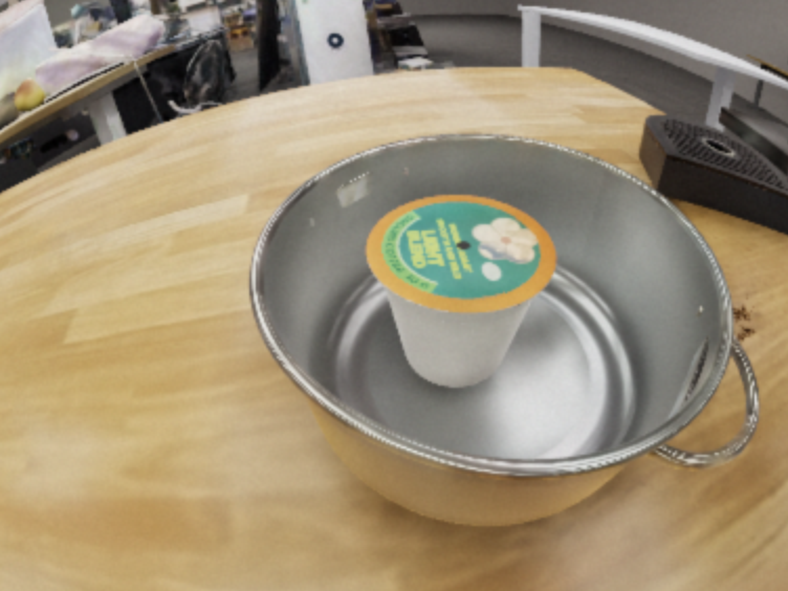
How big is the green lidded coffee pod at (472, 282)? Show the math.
Physical size ≈ 5.2 cm
Edge pixels: (437, 197), (502, 356)
Size in pixels = √((502 − 437)² + (356 − 197)²) = 172 px
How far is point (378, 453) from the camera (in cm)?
6.8
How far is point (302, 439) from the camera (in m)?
0.12
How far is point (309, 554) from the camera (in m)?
0.09
